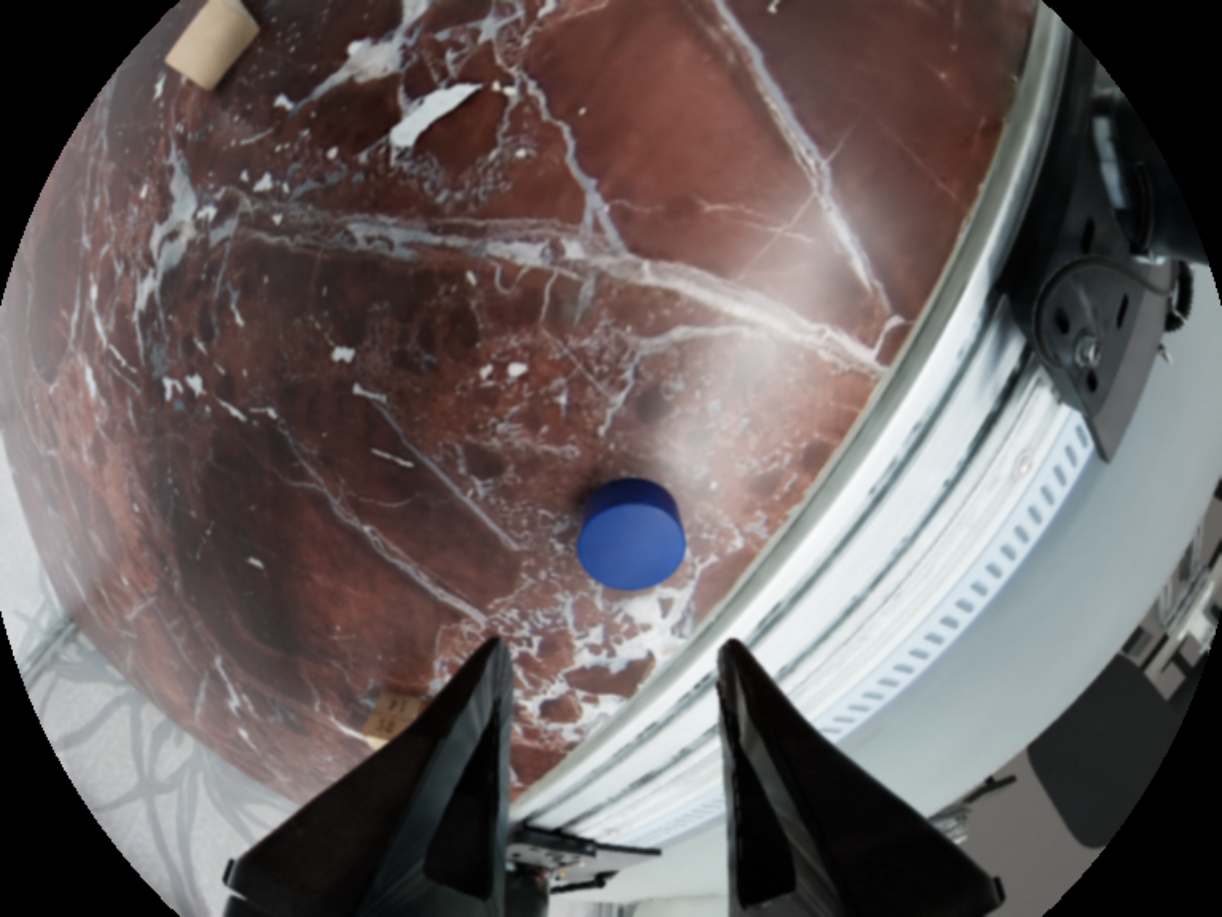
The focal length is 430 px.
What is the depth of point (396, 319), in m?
0.11
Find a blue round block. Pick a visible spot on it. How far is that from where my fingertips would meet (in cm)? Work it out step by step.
Where the fingertips would meet: pixel (615, 664), depth ≈ 9.5 cm
Blue round block: pixel (621, 540), depth ≈ 11.6 cm
Ahead = object depth - fingertip depth = 11.6 - 9.5 = 2.1 cm
Right of the fingertips ≈ 0.2 cm
Down from the fingertips ≈ -2.6 cm
Distance = sqrt(ahead^2 + right^2 + down^2) = sqrt(2.1^2 + 0.2^2 + (-2.6)^2) = 3.3 cm
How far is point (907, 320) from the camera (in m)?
0.10
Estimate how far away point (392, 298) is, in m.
0.10
